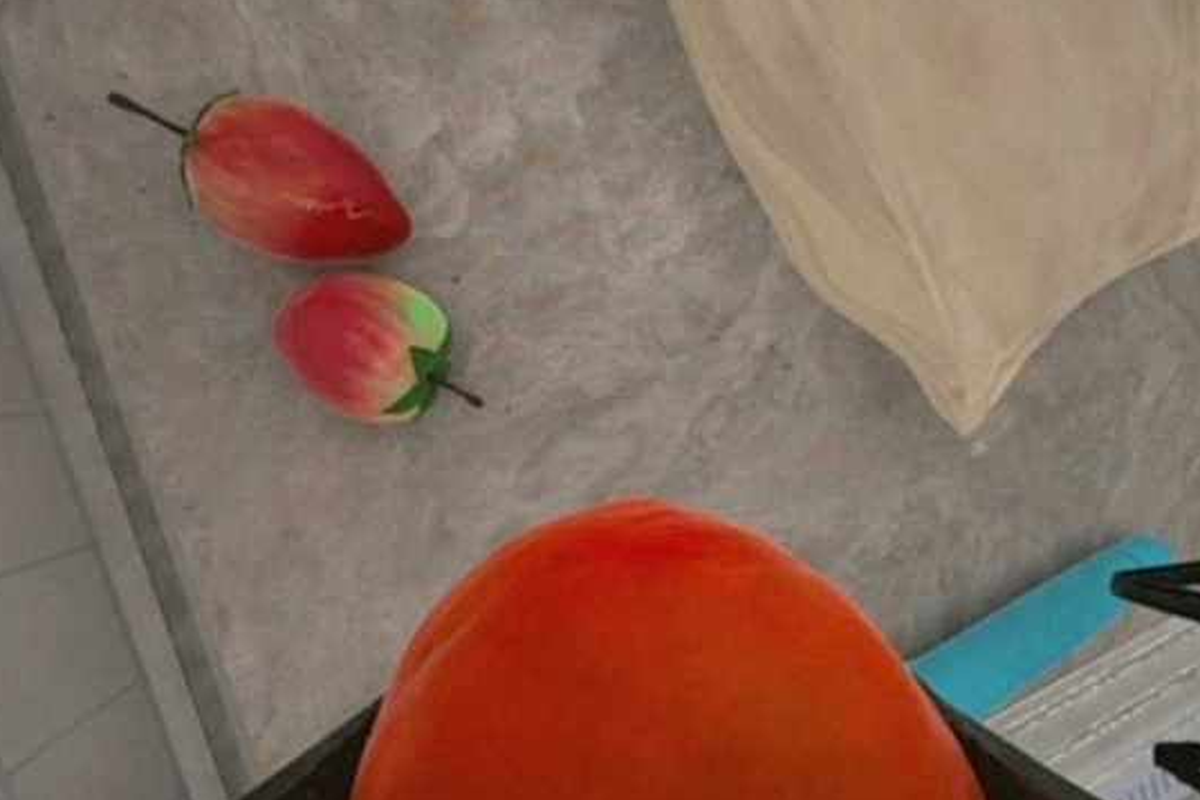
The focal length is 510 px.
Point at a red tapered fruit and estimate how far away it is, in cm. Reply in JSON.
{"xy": [346, 205], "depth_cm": 20.2}
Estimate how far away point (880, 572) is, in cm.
30.7
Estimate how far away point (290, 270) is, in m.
0.236
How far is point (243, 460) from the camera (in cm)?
23.1
